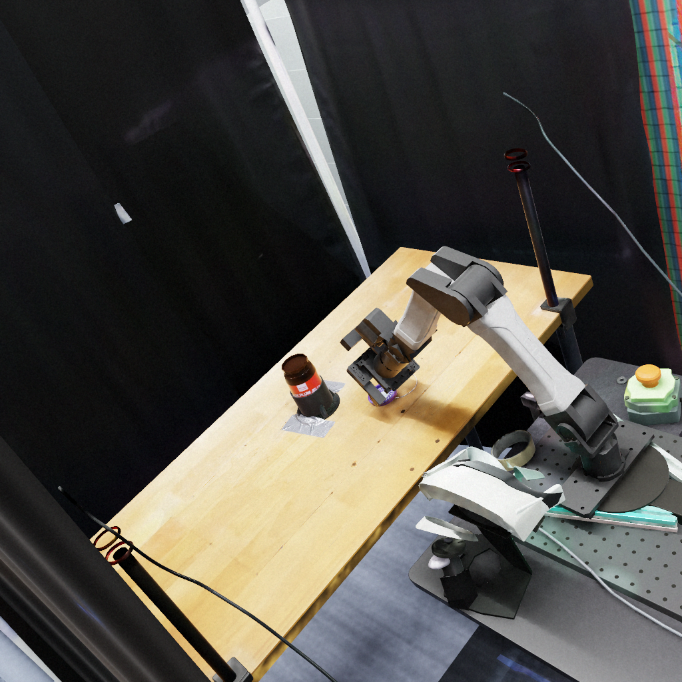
- distance from the black cylindrical holder located at (318,404) to the stop button located at (663,406): 0.7 m
- the black cylindrical holder located at (318,404) vs the white vr headset located at (497,503) depth delta: 0.6 m
- the spot at (138,449) camera range: 2.1 m
